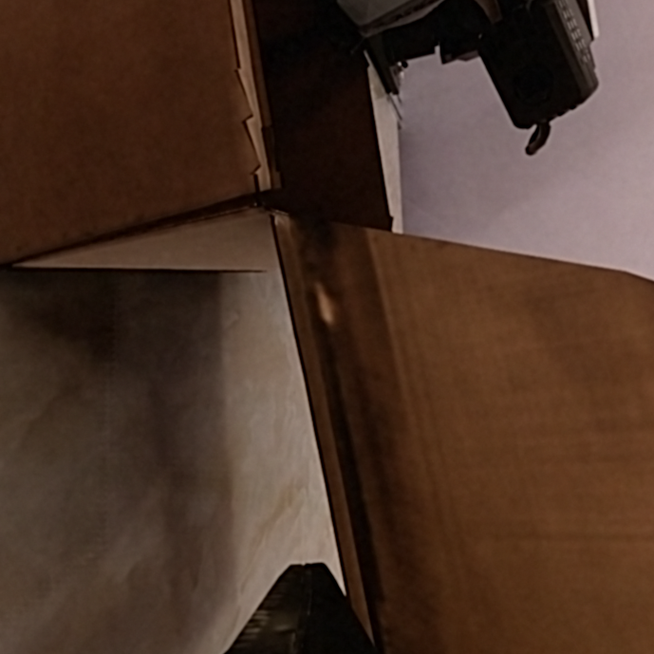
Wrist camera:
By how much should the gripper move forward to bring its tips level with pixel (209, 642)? Approx. 7.7 cm.
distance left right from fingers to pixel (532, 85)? Right by 10.7 cm.
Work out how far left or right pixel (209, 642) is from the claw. Left by 4.2 cm.
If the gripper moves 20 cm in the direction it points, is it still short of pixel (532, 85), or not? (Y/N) N.
